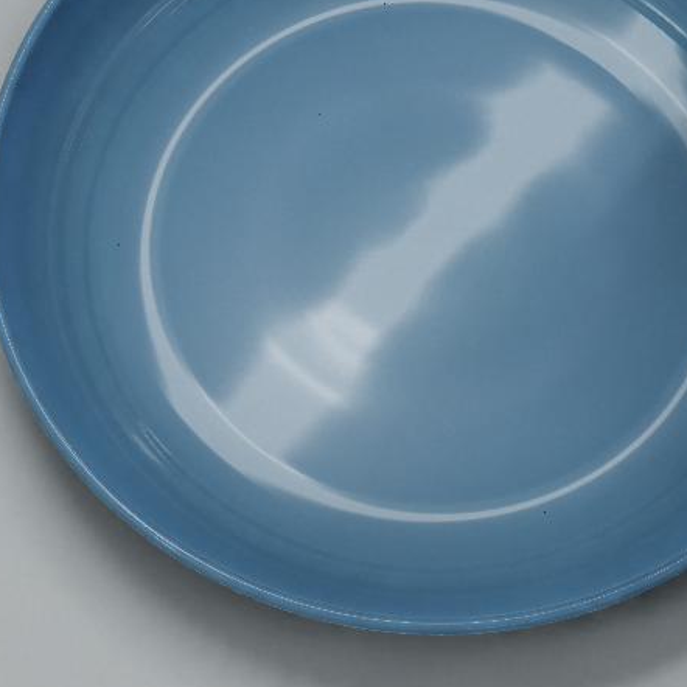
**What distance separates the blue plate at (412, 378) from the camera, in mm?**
About 790 millimeters from the camera.

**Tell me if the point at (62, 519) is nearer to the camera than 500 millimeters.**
no

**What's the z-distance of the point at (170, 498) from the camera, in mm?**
773 millimeters or so.

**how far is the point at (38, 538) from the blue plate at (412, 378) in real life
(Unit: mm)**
approx 89 millimeters

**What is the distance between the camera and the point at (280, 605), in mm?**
The camera is 743 millimeters from the point at (280, 605).

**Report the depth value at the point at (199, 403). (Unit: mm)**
It's 788 millimeters away.

